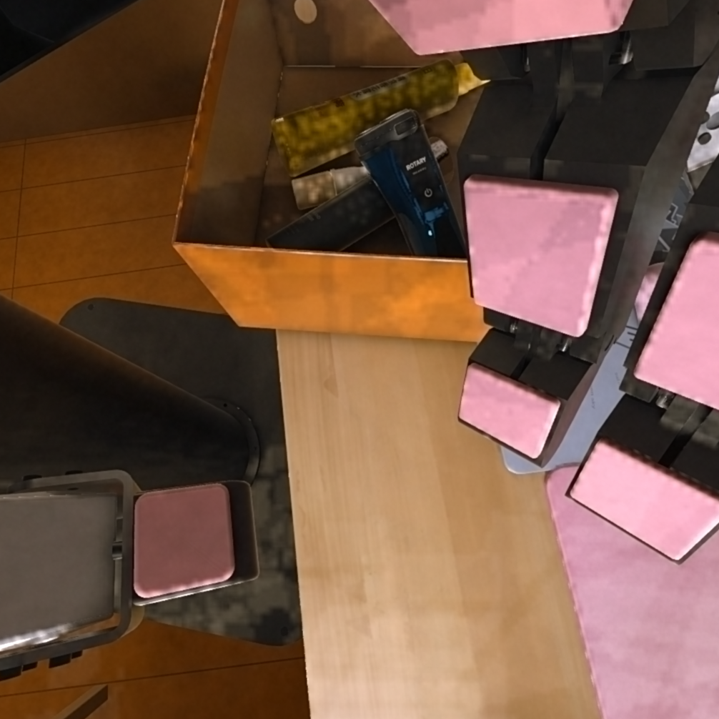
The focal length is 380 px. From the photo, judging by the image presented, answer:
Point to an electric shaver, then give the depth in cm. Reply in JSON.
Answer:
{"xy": [425, 192], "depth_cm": 29.2}

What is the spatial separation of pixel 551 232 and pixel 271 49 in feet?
1.434

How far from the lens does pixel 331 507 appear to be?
287 millimetres

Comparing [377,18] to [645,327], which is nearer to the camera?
[645,327]

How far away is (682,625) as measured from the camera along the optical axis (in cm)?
25.7

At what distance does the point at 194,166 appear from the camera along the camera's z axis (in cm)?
24.8

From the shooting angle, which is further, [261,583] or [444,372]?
[261,583]

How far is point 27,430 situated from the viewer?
208mm

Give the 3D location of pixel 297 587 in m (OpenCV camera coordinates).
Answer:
(-0.100, 0.366, 0.571)

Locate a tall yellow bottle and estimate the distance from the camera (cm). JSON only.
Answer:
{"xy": [306, 146], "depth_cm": 34.8}

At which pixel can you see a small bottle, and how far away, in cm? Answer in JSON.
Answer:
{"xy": [304, 186], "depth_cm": 34.8}

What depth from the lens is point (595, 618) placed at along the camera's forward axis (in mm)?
258

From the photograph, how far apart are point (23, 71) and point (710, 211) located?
1777 millimetres

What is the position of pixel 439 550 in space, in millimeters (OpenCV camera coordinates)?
(59, 146, 277)

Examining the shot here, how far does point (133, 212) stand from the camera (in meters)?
1.283

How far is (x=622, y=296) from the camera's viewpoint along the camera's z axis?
3.01 inches

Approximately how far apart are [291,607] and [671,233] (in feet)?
2.175

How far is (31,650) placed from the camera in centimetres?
6.6

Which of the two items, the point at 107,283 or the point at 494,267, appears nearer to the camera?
the point at 494,267

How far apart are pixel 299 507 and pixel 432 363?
16.0cm
